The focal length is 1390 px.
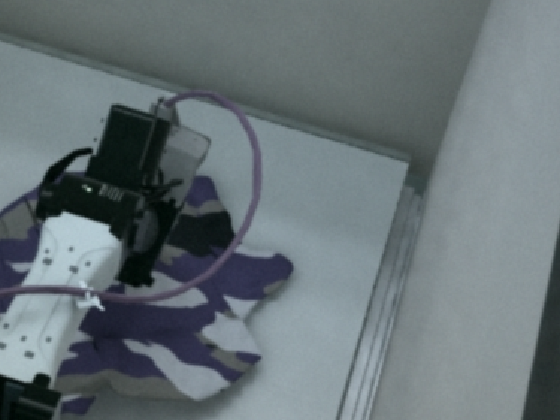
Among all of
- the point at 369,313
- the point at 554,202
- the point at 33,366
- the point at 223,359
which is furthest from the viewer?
the point at 369,313

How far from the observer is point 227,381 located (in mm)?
1413

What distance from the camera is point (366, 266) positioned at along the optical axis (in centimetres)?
154.3

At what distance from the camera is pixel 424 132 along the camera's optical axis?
5.312 feet

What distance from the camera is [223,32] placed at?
5.126 ft

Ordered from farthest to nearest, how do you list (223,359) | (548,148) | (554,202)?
(223,359) > (548,148) > (554,202)

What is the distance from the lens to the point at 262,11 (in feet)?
4.971

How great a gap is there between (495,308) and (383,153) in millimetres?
1012

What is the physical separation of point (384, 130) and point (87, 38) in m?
0.367

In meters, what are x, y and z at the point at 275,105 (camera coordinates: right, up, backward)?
(-0.005, 0.124, -1.651)

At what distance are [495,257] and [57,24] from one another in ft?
3.406

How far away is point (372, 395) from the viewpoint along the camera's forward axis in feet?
4.937

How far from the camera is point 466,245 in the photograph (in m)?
0.875

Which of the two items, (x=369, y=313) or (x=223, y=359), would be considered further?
(x=369, y=313)

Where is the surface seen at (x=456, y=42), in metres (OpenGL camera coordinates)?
(0.186, 0.177, -1.476)

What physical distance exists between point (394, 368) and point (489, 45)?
0.302 m

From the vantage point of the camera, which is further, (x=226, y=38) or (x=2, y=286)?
(x=226, y=38)

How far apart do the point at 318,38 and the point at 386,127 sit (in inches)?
6.32

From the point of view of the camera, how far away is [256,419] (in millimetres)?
1438

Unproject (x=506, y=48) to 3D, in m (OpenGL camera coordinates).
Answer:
(0.164, 0.116, -1.010)

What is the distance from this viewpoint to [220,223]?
152.3 centimetres

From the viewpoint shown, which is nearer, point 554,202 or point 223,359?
point 554,202

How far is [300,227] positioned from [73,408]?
1.143ft
